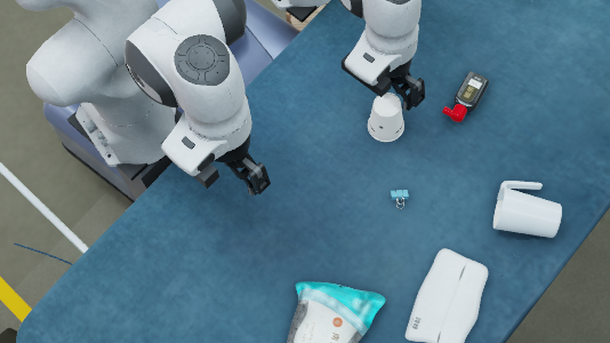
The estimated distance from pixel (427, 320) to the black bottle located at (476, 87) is 0.49 metres.
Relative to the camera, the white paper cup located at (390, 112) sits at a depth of 1.61 metres.
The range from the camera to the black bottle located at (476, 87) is 1.68 metres.
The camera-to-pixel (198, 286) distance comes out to 1.57 metres.
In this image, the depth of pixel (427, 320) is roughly 1.51 metres.
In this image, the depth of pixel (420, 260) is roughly 1.57 metres.
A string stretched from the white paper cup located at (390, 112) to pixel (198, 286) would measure 0.50 metres.
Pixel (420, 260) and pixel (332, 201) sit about 0.21 metres from each other.
